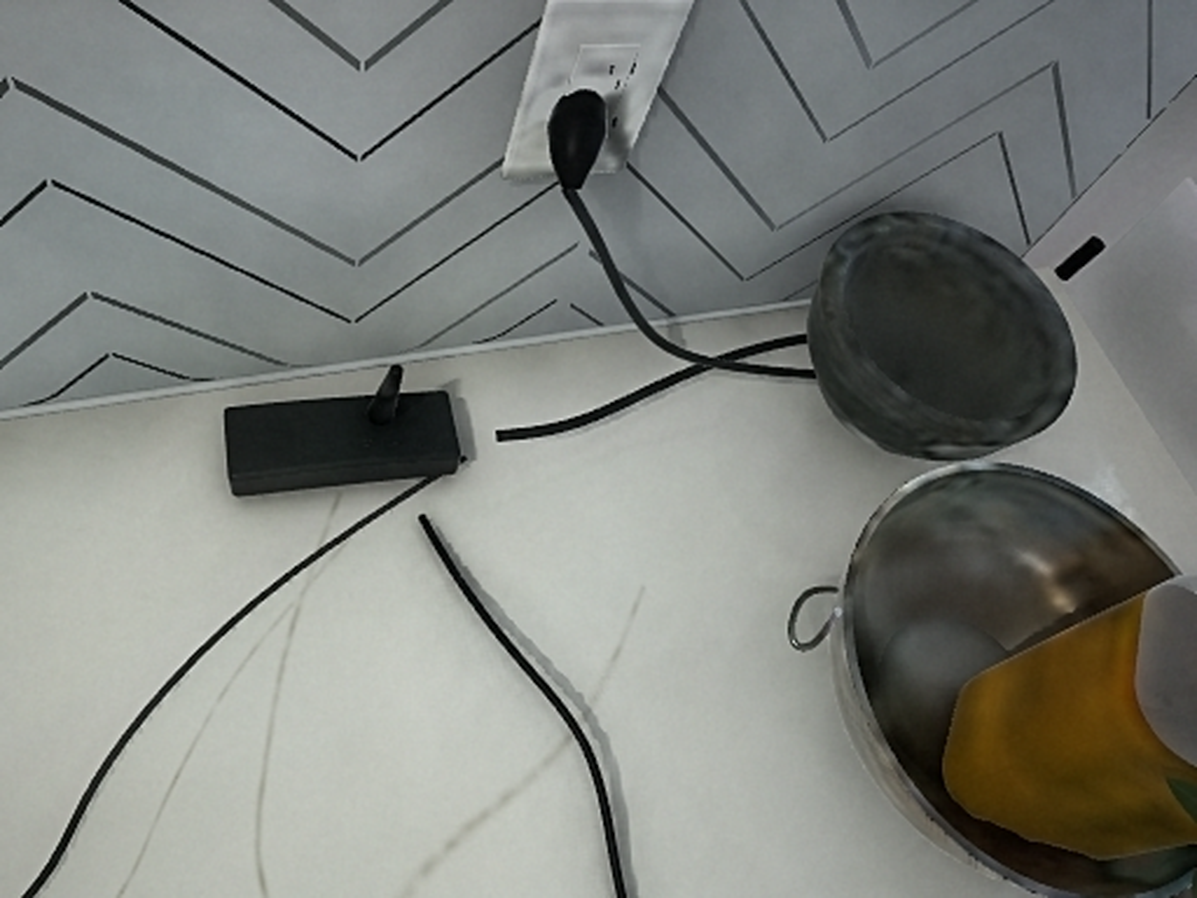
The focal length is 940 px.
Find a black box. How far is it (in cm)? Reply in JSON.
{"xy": [429, 438], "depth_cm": 62.5}
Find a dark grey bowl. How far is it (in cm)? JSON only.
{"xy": [919, 354], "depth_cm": 73.8}
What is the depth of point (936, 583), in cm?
68.5
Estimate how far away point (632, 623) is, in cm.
63.3
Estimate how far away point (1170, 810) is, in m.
0.502
